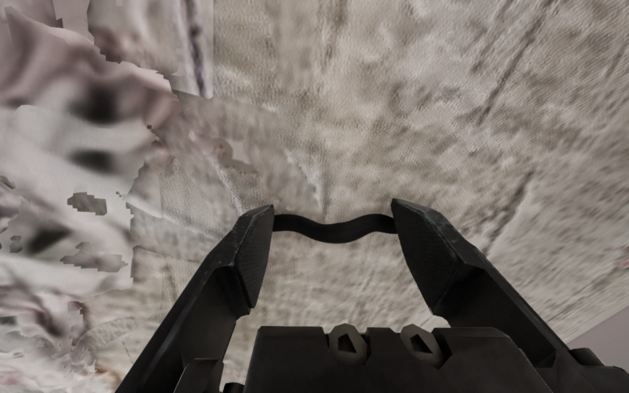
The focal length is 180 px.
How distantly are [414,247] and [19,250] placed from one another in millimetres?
237

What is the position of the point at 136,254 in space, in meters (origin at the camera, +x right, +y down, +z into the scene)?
(-0.117, 0.038, 0.121)

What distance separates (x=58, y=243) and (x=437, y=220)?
201 mm

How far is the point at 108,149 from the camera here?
0.08 metres

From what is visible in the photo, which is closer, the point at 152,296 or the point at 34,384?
the point at 152,296

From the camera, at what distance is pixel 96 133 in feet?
0.24

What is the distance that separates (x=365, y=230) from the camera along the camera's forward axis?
108 mm

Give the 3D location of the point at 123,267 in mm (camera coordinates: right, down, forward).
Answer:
(-125, 47, 121)

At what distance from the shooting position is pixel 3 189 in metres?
0.10

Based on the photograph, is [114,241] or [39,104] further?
[114,241]

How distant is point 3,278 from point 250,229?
7.12 inches

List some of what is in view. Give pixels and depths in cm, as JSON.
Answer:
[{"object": "black strip", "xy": [359, 230], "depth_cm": 10.7}]

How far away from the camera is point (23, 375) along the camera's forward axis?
17.2 centimetres

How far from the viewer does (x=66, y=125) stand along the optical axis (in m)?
0.07

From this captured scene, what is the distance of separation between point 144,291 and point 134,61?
0.498 feet

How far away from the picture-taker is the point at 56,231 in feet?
0.34

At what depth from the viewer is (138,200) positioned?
103mm

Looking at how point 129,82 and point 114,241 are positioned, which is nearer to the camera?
point 129,82
